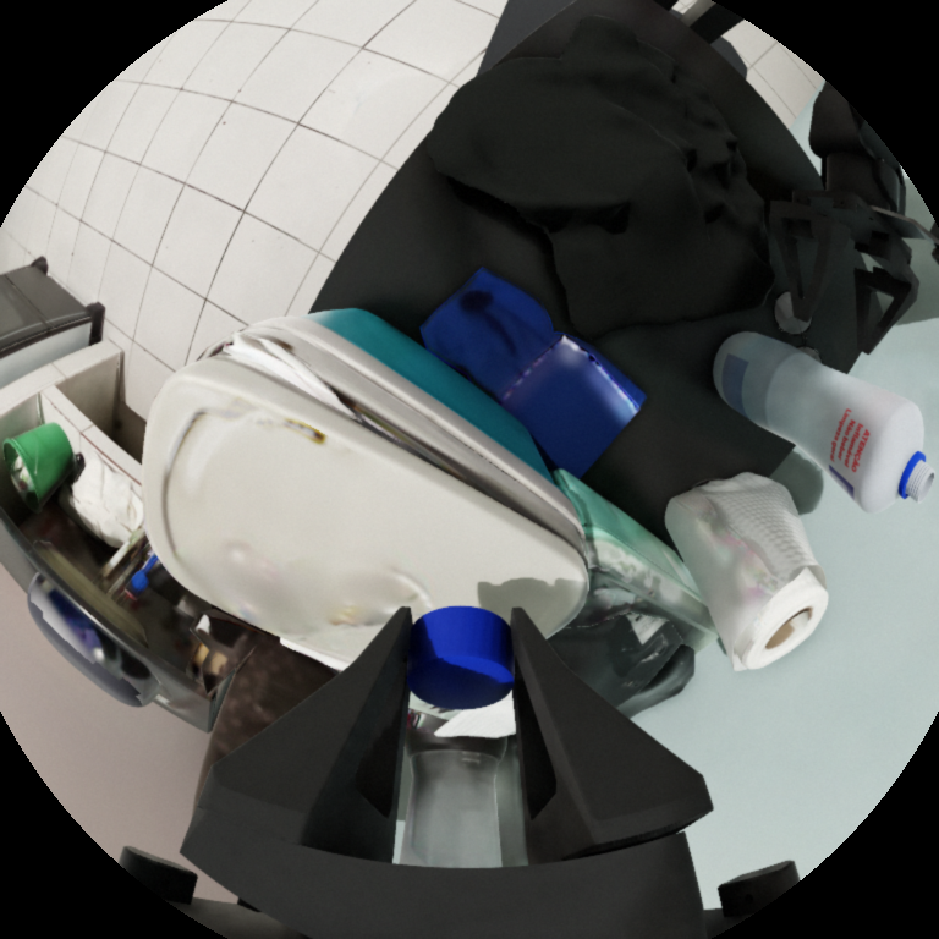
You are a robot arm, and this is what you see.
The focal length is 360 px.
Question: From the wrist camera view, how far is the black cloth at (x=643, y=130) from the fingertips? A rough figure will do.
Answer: 35 cm

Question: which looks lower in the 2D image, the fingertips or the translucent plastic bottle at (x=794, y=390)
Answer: The fingertips

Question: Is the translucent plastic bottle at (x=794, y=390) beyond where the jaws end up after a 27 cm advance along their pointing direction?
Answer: No

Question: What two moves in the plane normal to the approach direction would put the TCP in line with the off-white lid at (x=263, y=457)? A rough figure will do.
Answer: Left by 7 cm and up by 4 cm

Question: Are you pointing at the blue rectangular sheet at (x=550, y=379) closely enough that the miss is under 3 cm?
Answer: No

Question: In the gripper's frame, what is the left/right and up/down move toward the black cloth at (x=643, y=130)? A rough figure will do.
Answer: Right by 14 cm and up by 26 cm

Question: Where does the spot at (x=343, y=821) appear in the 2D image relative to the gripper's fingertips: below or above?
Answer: Below

